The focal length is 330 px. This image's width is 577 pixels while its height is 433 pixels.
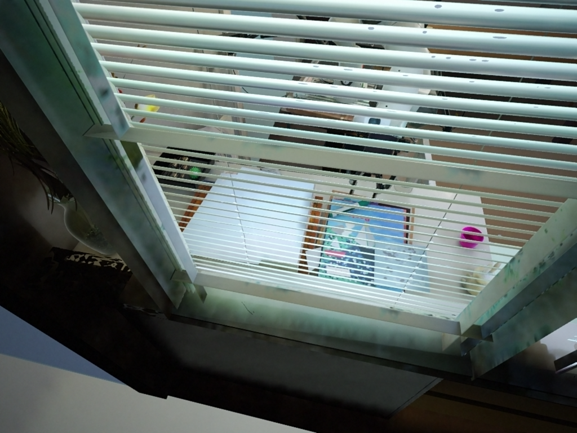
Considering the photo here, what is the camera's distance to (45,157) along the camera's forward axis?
36.5cm

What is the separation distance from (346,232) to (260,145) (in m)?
0.535

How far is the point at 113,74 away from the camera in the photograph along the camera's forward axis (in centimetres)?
62.3

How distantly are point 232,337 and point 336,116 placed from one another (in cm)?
112.6

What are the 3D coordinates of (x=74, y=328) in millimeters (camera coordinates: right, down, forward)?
(-626, 329, 963)

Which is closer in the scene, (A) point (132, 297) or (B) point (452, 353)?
(B) point (452, 353)

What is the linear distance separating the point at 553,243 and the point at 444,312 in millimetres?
376

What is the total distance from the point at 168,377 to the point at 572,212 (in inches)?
69.57

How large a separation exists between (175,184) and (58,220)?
320 mm

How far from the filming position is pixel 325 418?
1.578 metres

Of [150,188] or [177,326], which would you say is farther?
[177,326]

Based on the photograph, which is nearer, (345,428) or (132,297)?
(132,297)

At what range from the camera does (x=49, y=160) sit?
14.57 inches

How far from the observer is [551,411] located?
3.790ft

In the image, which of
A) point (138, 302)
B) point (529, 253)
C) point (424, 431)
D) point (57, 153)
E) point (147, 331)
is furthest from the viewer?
point (424, 431)

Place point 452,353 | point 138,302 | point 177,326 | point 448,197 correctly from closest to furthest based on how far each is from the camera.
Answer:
point 452,353, point 138,302, point 448,197, point 177,326

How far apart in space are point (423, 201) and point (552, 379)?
527mm

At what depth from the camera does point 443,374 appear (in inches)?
25.04

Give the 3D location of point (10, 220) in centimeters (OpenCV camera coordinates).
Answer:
(-61.3, 0.8, 72.5)

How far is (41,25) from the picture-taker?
319 mm

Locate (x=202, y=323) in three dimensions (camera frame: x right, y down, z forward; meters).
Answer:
(-0.185, 0.231, 0.709)

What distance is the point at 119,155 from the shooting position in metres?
0.440

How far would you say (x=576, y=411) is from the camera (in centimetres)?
110.7
